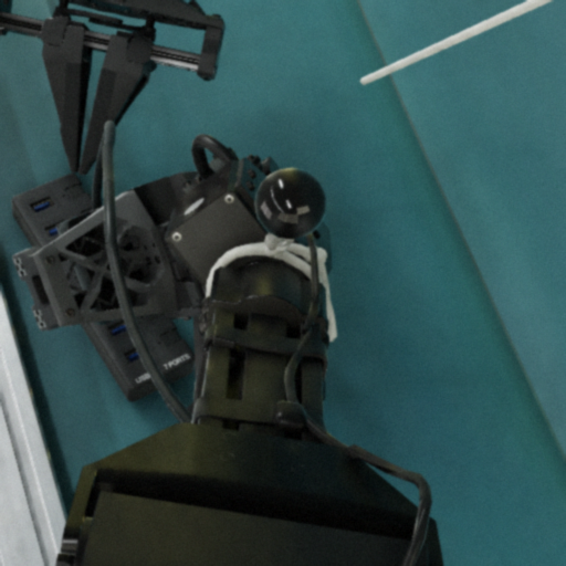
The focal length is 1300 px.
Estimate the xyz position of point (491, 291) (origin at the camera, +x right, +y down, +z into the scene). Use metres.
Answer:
(0.143, 0.006, 0.889)

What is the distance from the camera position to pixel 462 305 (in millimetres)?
887

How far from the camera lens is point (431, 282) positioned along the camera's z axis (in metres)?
0.893

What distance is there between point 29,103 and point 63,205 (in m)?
0.106

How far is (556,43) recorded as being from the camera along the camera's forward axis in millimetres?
785

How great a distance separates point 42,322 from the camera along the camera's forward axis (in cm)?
70.2

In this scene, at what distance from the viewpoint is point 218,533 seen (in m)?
0.336

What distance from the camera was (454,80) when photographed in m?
0.916

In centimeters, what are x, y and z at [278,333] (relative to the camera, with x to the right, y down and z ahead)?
(-0.2, 1.8, 47.4)

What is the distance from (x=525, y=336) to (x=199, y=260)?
1.286ft

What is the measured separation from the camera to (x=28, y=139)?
35.75 inches

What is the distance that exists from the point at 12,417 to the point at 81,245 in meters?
0.141

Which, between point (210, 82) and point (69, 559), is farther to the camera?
point (210, 82)

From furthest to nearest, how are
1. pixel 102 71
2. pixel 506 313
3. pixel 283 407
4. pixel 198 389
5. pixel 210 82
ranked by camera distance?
pixel 210 82 → pixel 506 313 → pixel 102 71 → pixel 198 389 → pixel 283 407

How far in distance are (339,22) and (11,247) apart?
1.058ft

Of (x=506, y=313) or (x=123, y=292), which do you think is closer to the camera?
(x=123, y=292)

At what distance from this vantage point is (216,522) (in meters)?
0.339
